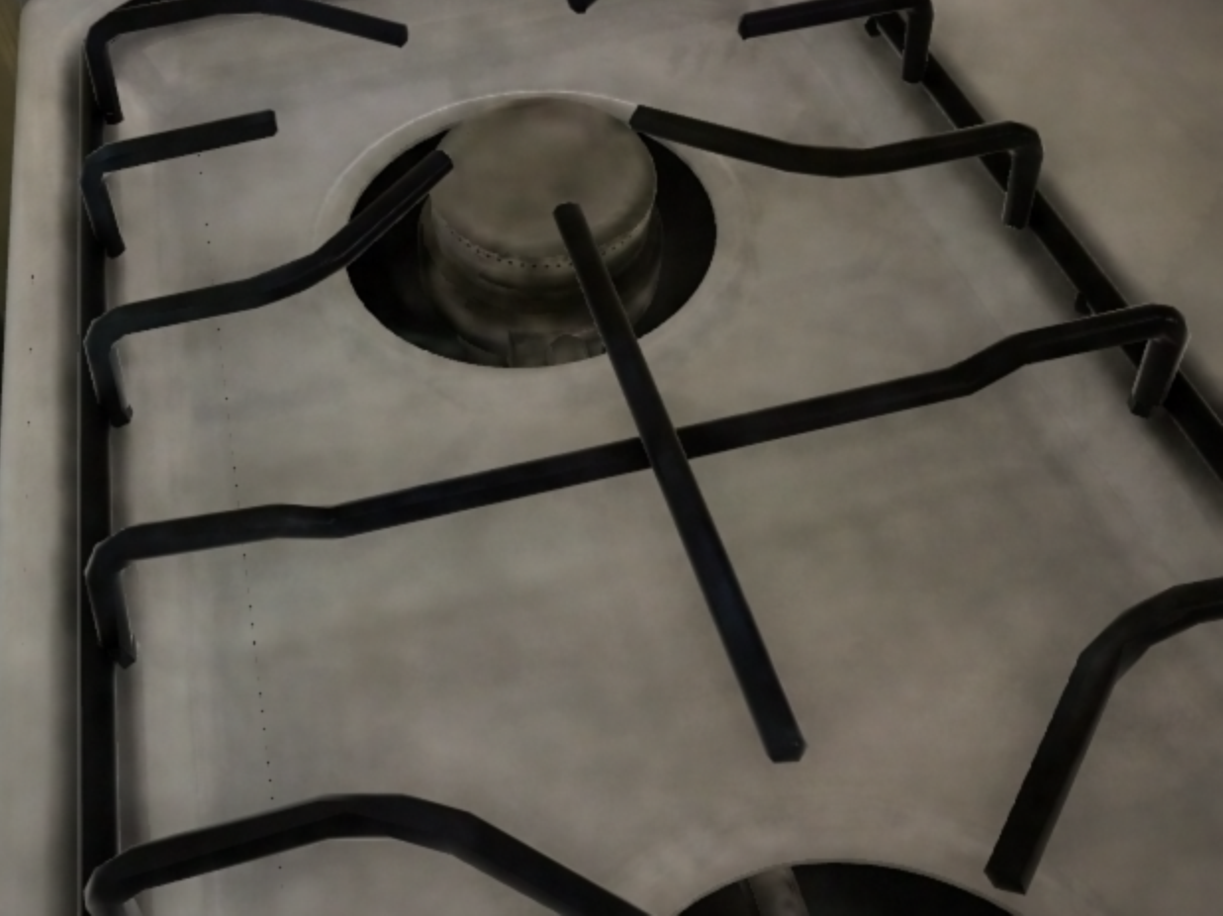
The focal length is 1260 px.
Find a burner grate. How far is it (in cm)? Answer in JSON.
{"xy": [743, 641], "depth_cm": 20.2}
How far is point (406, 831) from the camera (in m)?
0.186
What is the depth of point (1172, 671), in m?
0.246
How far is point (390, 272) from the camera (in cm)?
42.1
